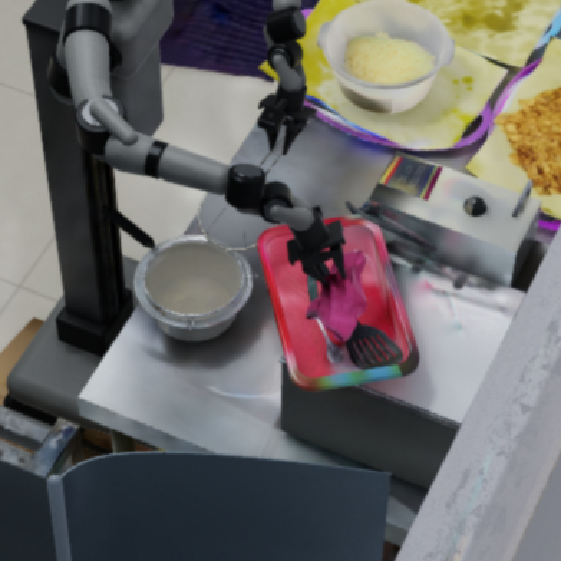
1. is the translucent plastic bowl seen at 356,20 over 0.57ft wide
yes
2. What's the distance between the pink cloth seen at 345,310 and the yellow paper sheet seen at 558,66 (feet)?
3.6ft
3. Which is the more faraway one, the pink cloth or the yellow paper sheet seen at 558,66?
the yellow paper sheet
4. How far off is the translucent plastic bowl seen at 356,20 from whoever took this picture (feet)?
12.9ft
